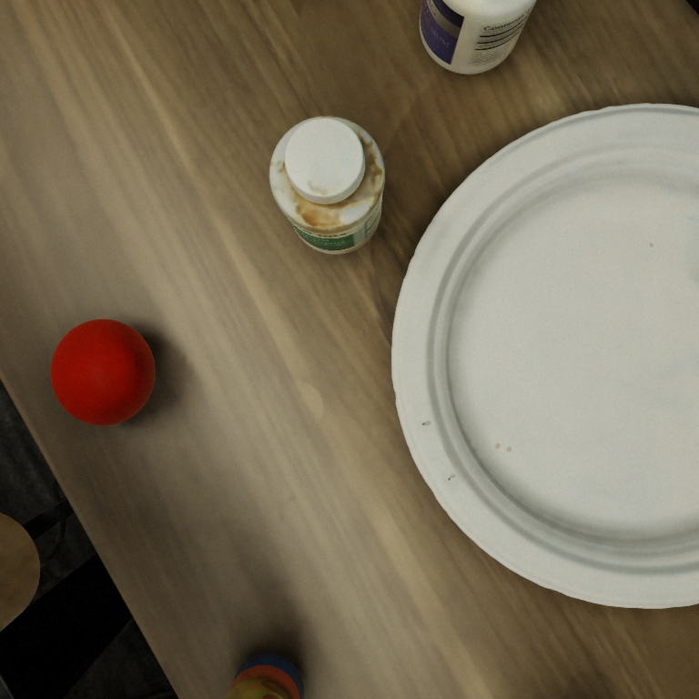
Query: What is the depth value of the red rounded toy at (x=92, y=387)?
Result: Roughly 29 centimeters
Query: What is the depth value of the surface at (x=670, y=633)?
Result: Roughly 33 centimeters
Query: What is the depth value of the surface at (x=272, y=507)?
Result: Roughly 33 centimeters
